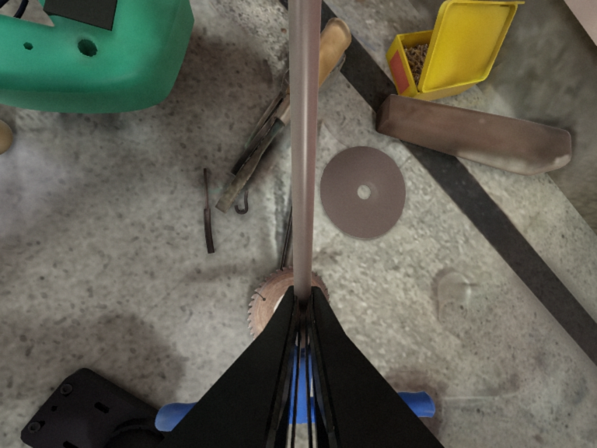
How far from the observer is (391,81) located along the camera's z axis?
1.018 feet

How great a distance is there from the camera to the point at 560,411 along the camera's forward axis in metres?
0.333

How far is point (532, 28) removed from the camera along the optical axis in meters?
0.261

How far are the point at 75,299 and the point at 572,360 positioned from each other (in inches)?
27.46

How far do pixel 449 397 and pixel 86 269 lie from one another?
1.576ft

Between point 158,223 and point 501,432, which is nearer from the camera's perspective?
point 158,223

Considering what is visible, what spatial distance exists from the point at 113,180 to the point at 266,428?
0.292 m

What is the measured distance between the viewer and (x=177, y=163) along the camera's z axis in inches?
9.76

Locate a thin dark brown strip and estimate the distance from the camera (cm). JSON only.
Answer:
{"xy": [210, 243], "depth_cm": 24.5}

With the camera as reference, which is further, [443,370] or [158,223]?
[443,370]

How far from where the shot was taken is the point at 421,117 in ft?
0.872

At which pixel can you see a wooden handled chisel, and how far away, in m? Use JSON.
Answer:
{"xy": [243, 177], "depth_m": 0.247}

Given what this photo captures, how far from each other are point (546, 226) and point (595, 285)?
142 millimetres

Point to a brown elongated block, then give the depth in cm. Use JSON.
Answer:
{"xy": [497, 141], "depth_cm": 27.6}

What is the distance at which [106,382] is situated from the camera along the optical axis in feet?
0.719

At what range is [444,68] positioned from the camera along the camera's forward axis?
0.884 ft

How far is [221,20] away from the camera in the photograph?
26.8cm

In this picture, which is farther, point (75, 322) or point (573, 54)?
point (573, 54)

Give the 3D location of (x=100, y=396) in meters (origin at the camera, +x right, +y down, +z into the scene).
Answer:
(-0.196, 0.171, 0.212)

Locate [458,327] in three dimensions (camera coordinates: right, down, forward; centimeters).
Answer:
(22.9, 14.8, 30.7)
